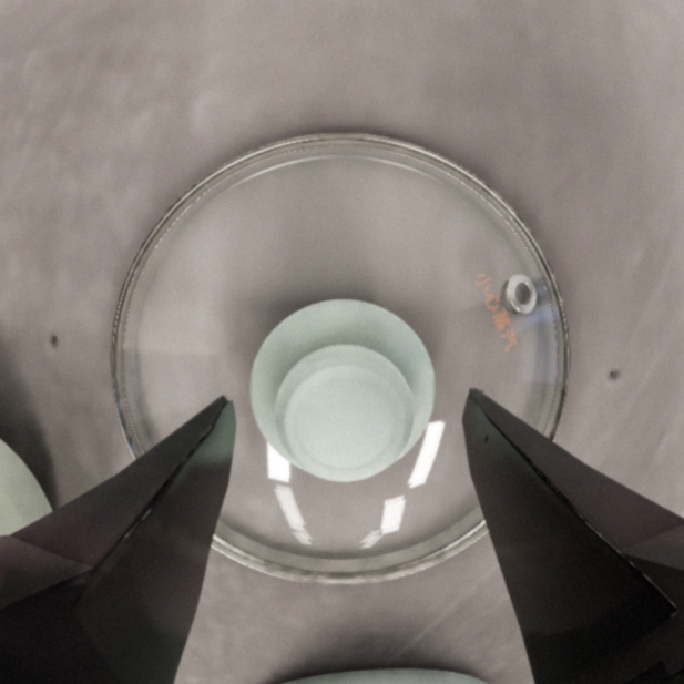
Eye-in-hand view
Q1. Depth to the point at (588, 134), please. (Unit: mm)
A1. 123

Q2. Can you tell how far the point at (189, 58) is from the camera, in mm?
A2. 117

Q3. Could you figure out which of the point at (291, 417) and the point at (232, 139) is farther away?
A3. point at (232, 139)

Q4. What distance separates the point at (190, 105) from the point at (291, 417), in mm?
A4. 119

Q5. What distance separates the point at (232, 139) from the point at (600, 334), in mm?
A5. 156

